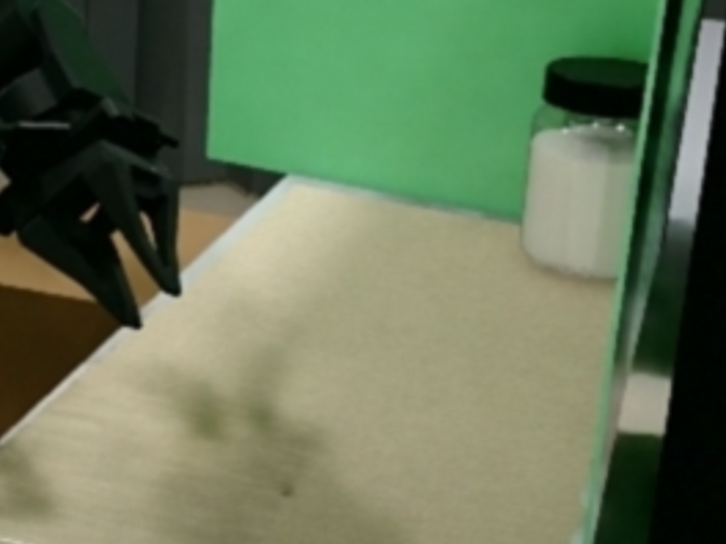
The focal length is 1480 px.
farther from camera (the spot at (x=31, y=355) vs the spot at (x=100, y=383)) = The spot at (x=31, y=355).
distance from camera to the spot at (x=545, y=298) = 119 cm.
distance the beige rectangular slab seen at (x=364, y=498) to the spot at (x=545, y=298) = 37 cm.
